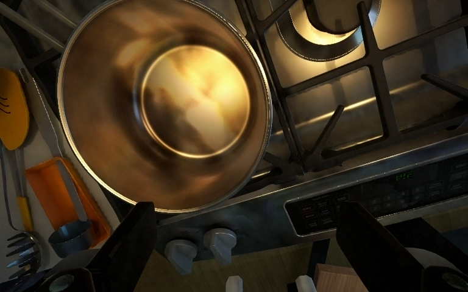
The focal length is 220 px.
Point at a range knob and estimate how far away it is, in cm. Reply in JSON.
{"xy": [183, 255], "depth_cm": 35.6}
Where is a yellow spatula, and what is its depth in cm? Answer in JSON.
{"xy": [10, 90], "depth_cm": 31.4}
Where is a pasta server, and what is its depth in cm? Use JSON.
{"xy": [33, 249], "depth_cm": 39.7}
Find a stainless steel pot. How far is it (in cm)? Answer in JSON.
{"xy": [152, 126], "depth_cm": 28.2}
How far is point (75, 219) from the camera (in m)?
0.40
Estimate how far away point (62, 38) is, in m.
0.32
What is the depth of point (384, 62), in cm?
30.6
